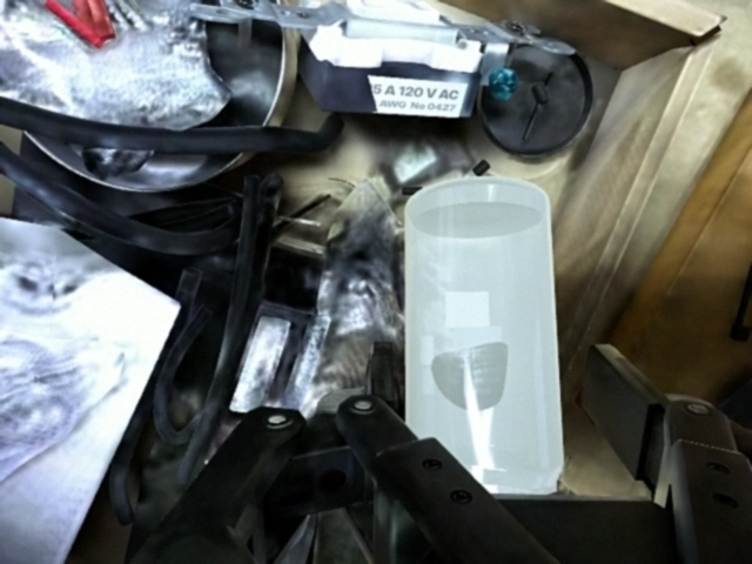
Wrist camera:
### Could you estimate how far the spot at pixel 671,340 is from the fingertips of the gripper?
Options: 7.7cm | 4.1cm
7.7cm

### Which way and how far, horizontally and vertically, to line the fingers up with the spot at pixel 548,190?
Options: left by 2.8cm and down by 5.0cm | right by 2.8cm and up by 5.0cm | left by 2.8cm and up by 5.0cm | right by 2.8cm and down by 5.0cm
right by 2.8cm and up by 5.0cm

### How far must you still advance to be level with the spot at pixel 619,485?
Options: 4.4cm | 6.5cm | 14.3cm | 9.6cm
4.4cm

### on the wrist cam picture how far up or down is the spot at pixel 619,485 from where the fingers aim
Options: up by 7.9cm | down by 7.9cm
down by 7.9cm

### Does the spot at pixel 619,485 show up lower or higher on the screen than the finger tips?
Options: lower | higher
lower

